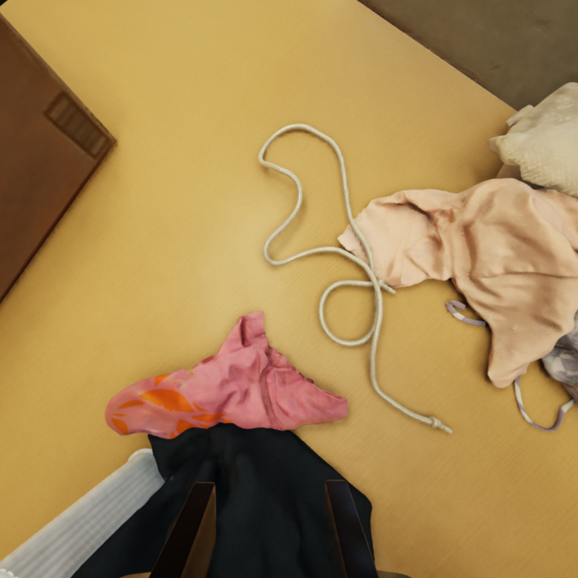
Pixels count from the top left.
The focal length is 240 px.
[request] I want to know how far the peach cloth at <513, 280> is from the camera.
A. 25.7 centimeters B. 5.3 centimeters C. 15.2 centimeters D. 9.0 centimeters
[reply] A
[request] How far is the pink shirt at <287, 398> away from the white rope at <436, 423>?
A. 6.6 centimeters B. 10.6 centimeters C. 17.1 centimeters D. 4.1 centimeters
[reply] C
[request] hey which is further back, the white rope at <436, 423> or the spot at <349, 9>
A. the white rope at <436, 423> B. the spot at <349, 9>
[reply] B
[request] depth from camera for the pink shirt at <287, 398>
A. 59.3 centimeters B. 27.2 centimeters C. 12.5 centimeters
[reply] B
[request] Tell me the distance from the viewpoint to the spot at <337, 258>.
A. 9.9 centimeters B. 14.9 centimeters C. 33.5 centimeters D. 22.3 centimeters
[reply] C
